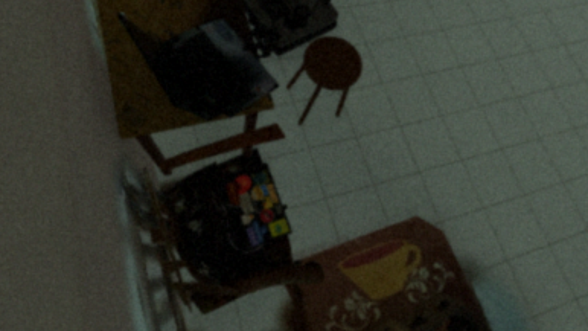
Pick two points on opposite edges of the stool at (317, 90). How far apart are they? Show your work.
Physical span: about 55.9 cm
Edge pixels: (300, 125), (345, 39)
Span in pixels = sqrt((345 - 300)^2 + (125 - 39)^2) = 97 px
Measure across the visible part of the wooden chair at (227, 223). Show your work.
Physical span: about 53.6 cm
Edge pixels: (205, 145), (248, 292)
Span in pixels = sqrt((248 - 205)^2 + (292 - 145)^2) = 153 px
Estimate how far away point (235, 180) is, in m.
1.501
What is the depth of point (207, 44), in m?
1.291
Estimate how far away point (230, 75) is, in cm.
126.3
